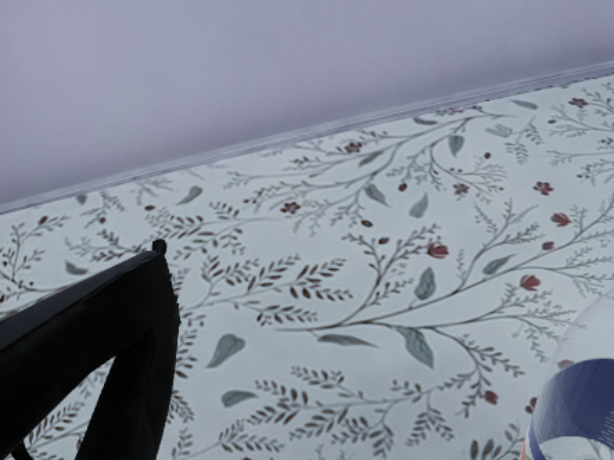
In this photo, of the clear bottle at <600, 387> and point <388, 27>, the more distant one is point <388, 27>.
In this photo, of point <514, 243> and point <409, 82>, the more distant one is point <409, 82>.
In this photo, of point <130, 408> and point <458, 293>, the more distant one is point <458, 293>.
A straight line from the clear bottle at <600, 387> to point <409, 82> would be 48 centimetres long.
